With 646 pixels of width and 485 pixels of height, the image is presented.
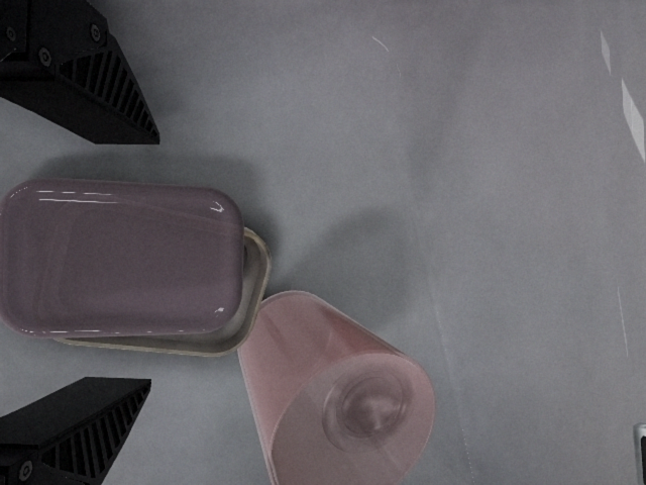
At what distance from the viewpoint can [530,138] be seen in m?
0.201

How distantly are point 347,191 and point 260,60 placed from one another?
0.087 meters

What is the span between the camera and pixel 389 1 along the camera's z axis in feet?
0.703

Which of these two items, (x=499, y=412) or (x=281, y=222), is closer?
(x=281, y=222)

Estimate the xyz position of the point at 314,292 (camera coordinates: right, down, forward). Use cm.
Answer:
(-0.5, 3.0, 27.5)

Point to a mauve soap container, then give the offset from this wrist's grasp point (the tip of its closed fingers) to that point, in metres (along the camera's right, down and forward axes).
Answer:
[190, 280], offset (0.021, 0.009, 0.001)

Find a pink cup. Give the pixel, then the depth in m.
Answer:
(336, 380), 0.268 m

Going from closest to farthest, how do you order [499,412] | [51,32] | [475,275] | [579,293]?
[51,32], [579,293], [475,275], [499,412]

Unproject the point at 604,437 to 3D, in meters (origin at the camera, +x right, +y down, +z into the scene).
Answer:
(0.147, 0.101, 0.236)

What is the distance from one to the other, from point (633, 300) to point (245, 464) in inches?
9.13

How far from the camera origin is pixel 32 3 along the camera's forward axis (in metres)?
0.111

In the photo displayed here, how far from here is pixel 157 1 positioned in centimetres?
16.8

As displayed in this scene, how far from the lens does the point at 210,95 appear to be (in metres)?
0.218

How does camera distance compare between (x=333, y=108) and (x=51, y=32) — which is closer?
(x=51, y=32)

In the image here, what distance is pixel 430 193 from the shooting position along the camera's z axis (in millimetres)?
268

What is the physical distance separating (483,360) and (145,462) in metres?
0.212

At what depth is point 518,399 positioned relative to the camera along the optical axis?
279 mm

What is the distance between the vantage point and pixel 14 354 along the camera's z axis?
0.696ft

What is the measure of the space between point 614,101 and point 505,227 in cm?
7.9
